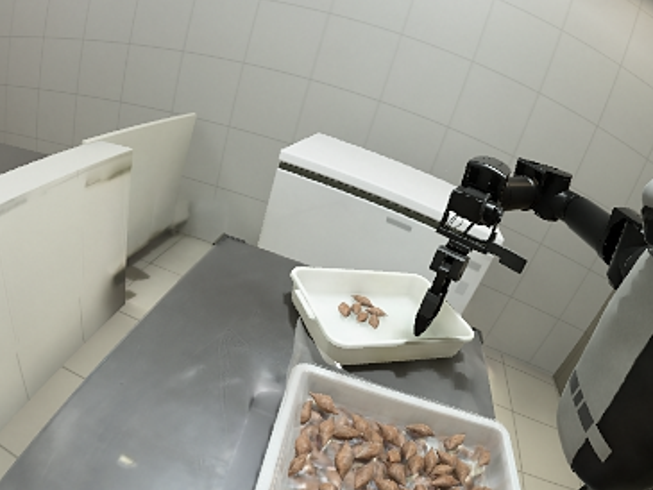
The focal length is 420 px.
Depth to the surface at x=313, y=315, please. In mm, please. about 784 mm
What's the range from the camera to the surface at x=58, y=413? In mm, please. about 484 mm
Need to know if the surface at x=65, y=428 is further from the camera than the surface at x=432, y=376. no
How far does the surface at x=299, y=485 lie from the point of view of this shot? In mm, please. about 495 mm
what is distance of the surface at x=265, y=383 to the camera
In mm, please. about 682 mm
